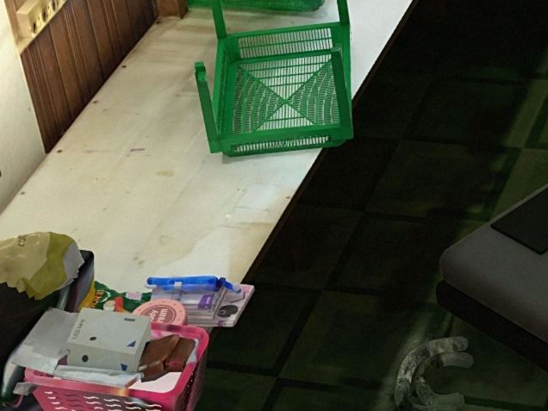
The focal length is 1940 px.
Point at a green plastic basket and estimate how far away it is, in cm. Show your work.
Pixel: (223, 102)
Edges: (213, 96), (351, 82)
Span in the image = sqrt((351 - 213)^2 + (96 - 82)^2) = 139 px
Actual span ≈ 26.2 cm
Distance from the camera = focal length * actual span / span in the image = 1940 * 26.2 / 139 = 365.7 cm
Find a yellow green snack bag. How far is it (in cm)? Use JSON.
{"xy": [51, 269], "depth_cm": 309.8}
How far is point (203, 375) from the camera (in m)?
3.02
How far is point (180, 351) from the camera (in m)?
2.94
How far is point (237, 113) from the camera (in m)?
3.69
